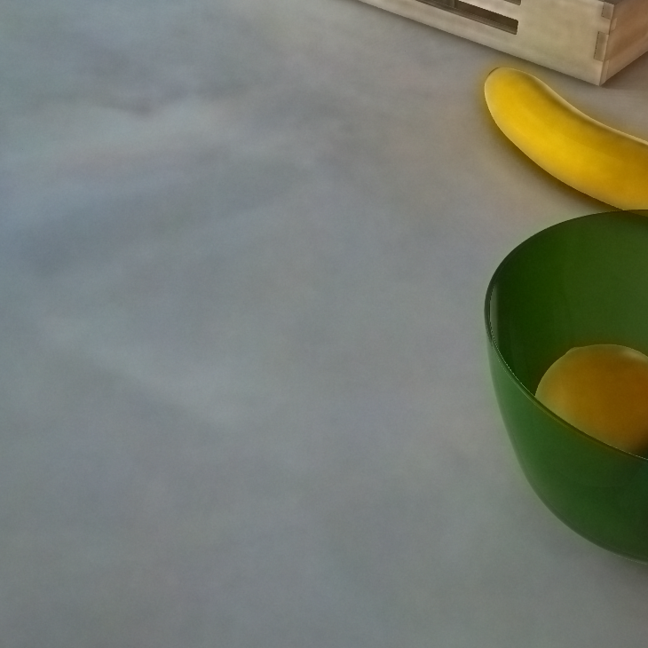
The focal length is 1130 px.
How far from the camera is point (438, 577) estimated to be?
419mm

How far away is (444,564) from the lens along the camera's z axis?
42.4cm

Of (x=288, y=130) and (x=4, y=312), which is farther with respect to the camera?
(x=288, y=130)

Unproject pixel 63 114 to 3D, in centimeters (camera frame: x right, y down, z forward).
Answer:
(-15.6, -12.6, 68.9)

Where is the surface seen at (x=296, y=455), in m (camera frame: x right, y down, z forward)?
(-0.011, 0.055, 0.468)

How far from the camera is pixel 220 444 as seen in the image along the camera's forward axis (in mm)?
473

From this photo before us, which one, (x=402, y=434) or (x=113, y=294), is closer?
(x=402, y=434)

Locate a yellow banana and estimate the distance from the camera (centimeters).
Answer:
[632,172], 59.1 centimeters

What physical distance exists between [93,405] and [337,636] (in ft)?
0.52

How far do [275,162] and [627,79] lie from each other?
25.3cm

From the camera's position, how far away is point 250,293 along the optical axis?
1.817ft

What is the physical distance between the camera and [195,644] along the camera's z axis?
1.300 ft

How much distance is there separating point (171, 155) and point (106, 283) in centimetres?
12.4

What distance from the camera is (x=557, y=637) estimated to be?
1.308 feet

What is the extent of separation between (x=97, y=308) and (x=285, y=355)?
3.78 inches

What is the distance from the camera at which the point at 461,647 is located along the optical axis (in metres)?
0.40

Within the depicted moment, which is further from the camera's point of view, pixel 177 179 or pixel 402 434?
pixel 177 179

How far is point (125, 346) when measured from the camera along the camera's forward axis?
0.52 metres
